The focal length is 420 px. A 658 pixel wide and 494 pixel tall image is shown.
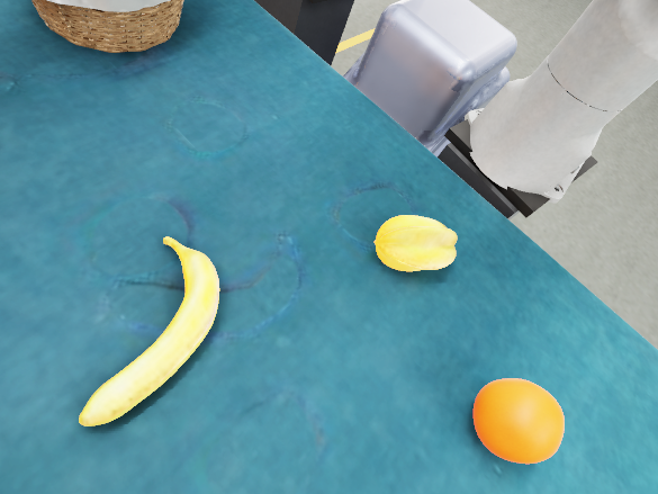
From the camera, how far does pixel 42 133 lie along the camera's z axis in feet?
1.459

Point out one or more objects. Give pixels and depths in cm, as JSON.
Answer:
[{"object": "yellow banana", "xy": [191, 329], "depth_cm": 35.7}, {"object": "yellow star fruit", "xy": [404, 232], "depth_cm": 46.0}, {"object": "orange", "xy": [510, 427], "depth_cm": 37.8}]

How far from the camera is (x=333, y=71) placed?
657 mm

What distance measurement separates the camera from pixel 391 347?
0.450m

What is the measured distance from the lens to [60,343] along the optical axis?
34.5cm

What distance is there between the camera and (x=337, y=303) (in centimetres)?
45.6

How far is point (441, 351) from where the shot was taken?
1.529 feet

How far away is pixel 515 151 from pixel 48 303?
0.586 m

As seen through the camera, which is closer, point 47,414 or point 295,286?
point 47,414

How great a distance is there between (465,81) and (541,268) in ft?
1.140

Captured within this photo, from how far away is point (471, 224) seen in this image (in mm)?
580

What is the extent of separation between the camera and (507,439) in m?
0.380

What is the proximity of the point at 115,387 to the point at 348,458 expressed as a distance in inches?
8.47

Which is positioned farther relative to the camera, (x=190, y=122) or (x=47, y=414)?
(x=190, y=122)

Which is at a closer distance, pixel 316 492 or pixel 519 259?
pixel 316 492

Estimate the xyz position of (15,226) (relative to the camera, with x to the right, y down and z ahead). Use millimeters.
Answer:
(-311, -20, 384)

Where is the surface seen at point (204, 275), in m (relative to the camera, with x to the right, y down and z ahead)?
(-0.121, 0.028, 0.386)

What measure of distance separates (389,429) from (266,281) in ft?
0.630
